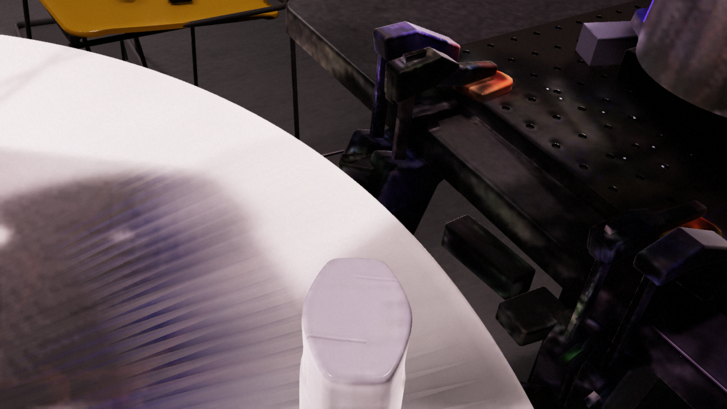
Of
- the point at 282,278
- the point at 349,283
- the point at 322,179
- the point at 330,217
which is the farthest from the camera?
the point at 322,179

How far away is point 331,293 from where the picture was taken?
0.677 feet

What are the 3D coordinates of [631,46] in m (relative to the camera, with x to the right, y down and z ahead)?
(0.210, -0.124, 0.576)

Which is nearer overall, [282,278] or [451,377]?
[451,377]

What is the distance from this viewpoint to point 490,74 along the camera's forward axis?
531 mm

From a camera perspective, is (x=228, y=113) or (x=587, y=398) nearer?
(x=587, y=398)

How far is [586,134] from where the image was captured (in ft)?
1.654

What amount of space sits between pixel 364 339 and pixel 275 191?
249 mm

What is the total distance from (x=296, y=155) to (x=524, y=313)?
0.170 meters

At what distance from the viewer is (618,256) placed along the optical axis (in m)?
0.375

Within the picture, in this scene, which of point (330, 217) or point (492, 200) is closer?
point (330, 217)

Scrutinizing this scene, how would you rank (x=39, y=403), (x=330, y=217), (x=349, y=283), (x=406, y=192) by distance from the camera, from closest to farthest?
(x=349, y=283) < (x=39, y=403) < (x=330, y=217) < (x=406, y=192)

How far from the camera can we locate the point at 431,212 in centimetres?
207.0

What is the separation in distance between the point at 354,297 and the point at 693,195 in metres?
0.333

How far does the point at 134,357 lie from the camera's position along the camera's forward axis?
334mm

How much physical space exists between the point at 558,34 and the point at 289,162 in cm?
28.7

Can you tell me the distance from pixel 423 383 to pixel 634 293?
0.491ft

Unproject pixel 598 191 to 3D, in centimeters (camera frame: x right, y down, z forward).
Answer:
(14.6, -0.8, 45.7)

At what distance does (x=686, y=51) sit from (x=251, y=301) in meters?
0.326

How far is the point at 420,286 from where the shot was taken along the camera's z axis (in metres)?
0.380

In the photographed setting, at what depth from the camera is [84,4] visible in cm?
132.3

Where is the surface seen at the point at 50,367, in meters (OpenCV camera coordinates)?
(-0.139, 0.073, 0.326)

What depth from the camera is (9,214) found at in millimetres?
404
